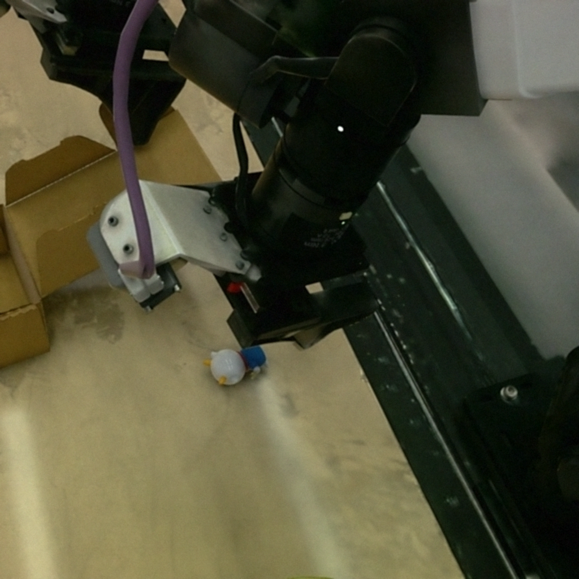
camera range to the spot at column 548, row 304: 68.4 cm
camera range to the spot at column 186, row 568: 52.5 cm
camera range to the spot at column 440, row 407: 61.5 cm
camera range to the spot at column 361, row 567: 53.6 cm
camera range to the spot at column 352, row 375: 62.9 cm
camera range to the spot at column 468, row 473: 58.5 cm
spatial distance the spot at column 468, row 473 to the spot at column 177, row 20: 60.9 cm
